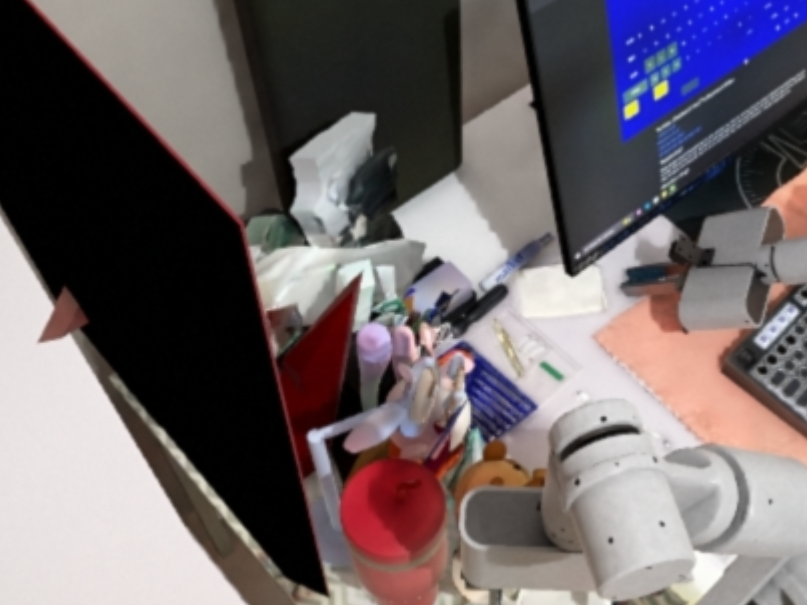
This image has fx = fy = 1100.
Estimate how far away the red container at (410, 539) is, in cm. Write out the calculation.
Actual size ≈ 9.2 cm
Endpoints: (344, 539), (446, 539)
Apparent size = 446 - 344 = 102 px
Distance = focal length · actual size / apparent size = 1100 · 9.2 / 102 = 99.2 cm
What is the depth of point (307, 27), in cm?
106.5
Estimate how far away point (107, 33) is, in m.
1.034
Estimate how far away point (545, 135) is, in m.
1.086
